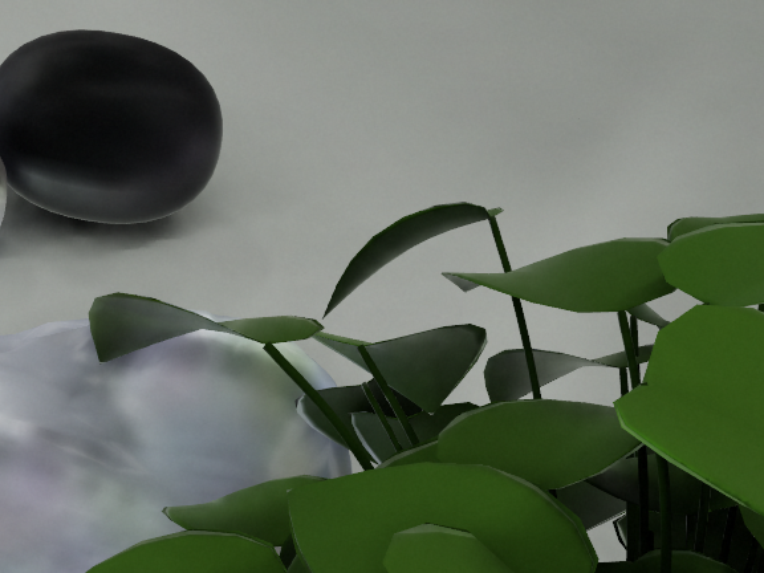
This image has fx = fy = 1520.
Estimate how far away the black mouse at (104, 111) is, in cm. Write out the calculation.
Physical span: about 9.5 cm
Edge pixels: (83, 219), (120, 33)
Span in the image = sqrt((120 - 83)^2 + (219 - 33)^2) = 190 px
Depth = focal length * physical span / span in the image = 1520 * 9.5 / 190 = 76.0 cm
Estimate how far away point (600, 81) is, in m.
1.022
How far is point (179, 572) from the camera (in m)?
0.339
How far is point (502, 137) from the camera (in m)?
0.939
